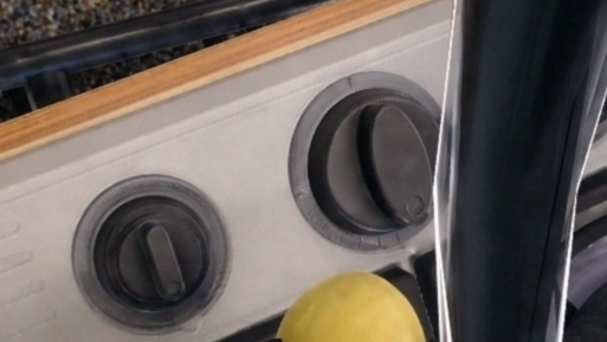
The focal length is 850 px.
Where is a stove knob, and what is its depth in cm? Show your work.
Position in the image: (150, 243)
Endpoints: (93, 253), (210, 253)
Span in pixels = 210 - 93 = 117 px
Real span ≈ 3.5 cm
Distance from the camera = focal length · real span / span in pixels = 850 · 3.5 / 117 = 25.4 cm
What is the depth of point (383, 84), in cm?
27.6
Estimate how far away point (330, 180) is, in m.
0.264
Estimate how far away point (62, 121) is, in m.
0.262
